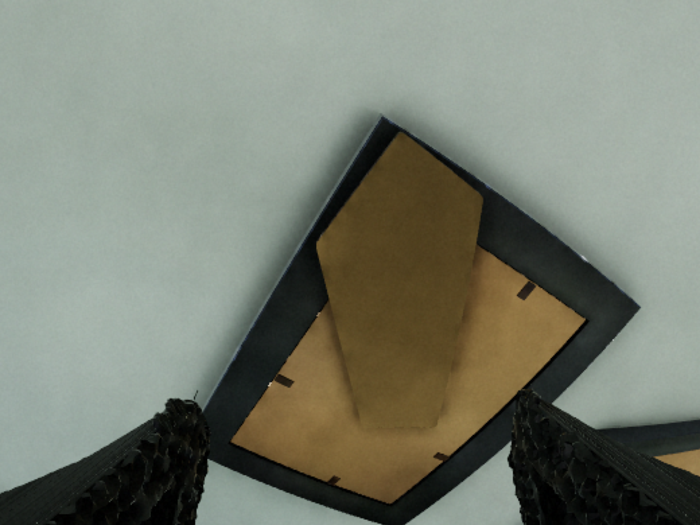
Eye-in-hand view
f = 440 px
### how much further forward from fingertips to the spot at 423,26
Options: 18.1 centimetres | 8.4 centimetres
8.4 centimetres

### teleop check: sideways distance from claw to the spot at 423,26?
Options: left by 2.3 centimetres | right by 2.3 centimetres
right by 2.3 centimetres

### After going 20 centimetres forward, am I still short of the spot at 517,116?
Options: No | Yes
No

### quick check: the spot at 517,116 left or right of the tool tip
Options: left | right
right

